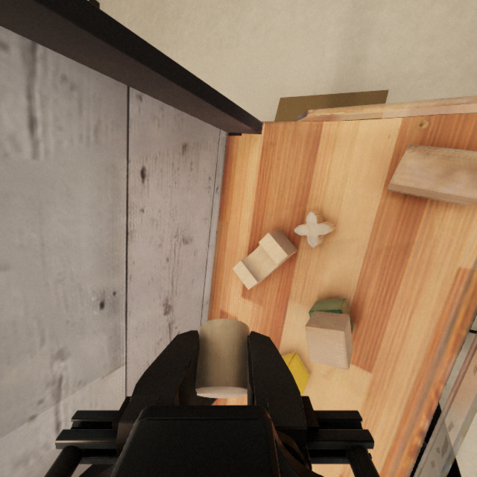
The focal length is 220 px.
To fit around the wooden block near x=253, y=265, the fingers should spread 1.1 in.
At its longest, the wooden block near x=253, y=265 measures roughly 2.6 in.
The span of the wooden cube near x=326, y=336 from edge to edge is 1.5 in.
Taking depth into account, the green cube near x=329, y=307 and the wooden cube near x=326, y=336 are 1.5 in apart.
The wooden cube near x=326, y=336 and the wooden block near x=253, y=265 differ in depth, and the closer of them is the wooden cube.
